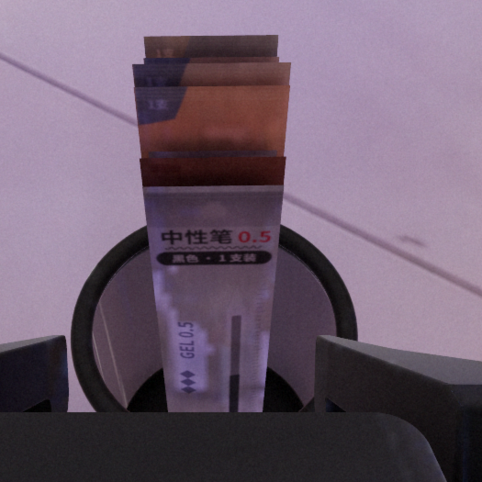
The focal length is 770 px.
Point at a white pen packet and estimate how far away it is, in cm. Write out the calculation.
Pixel: (196, 309)
Endpoints: (155, 298), (273, 298)
Span in the image = 273 − 155 = 118 px
Actual span ≈ 3.1 cm
Depth = focal length × actual span ÷ span in the image = 770 × 3.1 ÷ 118 = 20.2 cm
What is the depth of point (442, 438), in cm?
7.4
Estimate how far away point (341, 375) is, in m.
0.120
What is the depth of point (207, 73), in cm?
17.7
